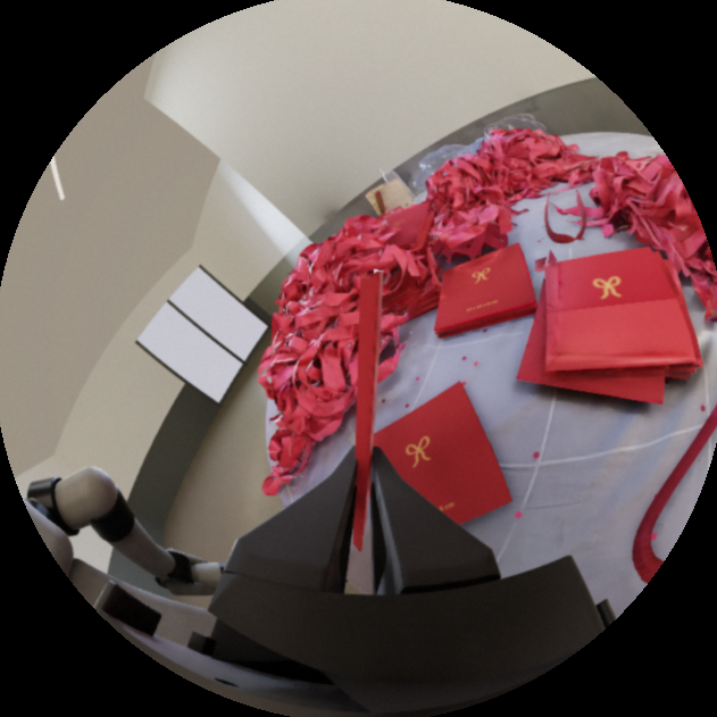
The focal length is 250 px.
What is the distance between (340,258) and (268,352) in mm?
225

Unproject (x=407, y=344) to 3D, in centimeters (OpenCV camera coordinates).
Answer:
(7.5, -2.1, 38.2)

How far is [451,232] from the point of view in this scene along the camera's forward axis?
35.8cm

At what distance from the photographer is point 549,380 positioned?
17.1 cm

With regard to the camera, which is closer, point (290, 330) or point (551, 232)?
point (551, 232)

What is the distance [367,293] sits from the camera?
68mm

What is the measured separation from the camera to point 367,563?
19.5 centimetres

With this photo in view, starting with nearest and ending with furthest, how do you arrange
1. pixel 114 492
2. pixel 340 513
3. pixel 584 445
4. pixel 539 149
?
pixel 340 513 < pixel 584 445 < pixel 114 492 < pixel 539 149

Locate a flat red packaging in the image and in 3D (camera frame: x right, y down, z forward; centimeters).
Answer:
(367, 418), at (0.3, 1.9, 8.0)

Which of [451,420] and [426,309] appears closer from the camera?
[451,420]

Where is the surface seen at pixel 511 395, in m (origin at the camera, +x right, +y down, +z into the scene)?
(0.148, 0.036, 0.211)

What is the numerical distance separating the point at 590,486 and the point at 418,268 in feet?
1.256

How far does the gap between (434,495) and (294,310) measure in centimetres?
39.8

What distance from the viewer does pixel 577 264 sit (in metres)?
0.184

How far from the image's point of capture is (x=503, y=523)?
145 millimetres

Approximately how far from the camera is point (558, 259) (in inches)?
9.78

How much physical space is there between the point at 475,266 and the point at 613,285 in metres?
0.223

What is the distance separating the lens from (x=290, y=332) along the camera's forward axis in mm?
465
